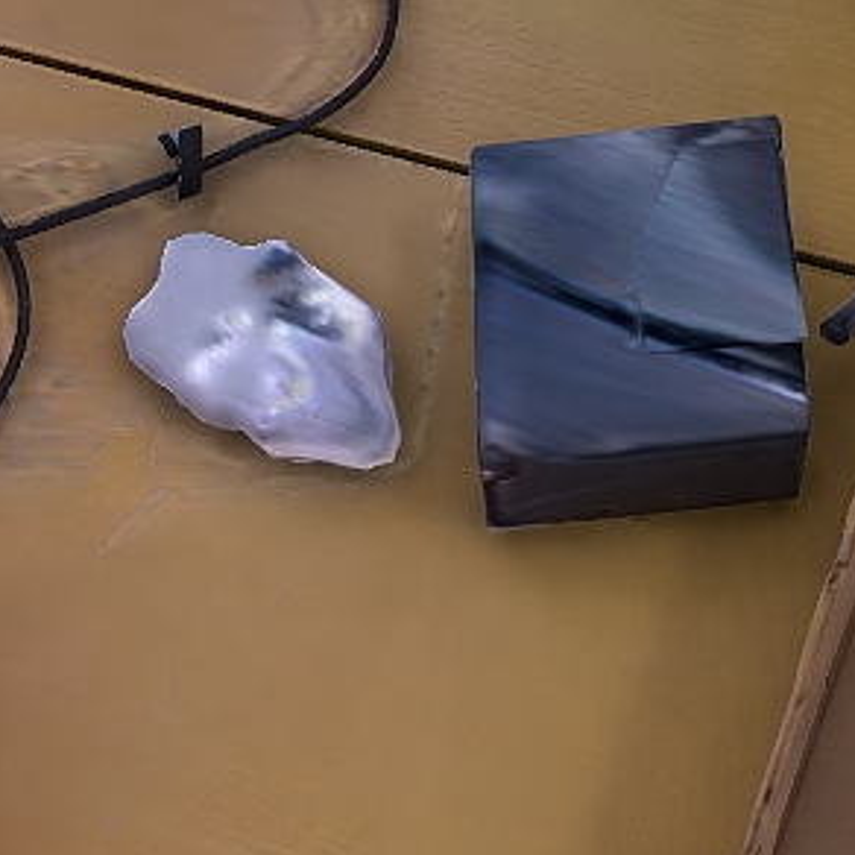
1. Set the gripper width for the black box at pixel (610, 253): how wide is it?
approximately 3.6 inches
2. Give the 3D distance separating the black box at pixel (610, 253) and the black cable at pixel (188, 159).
approximately 5.7 inches
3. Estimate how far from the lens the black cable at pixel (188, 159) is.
approximately 27.2 inches
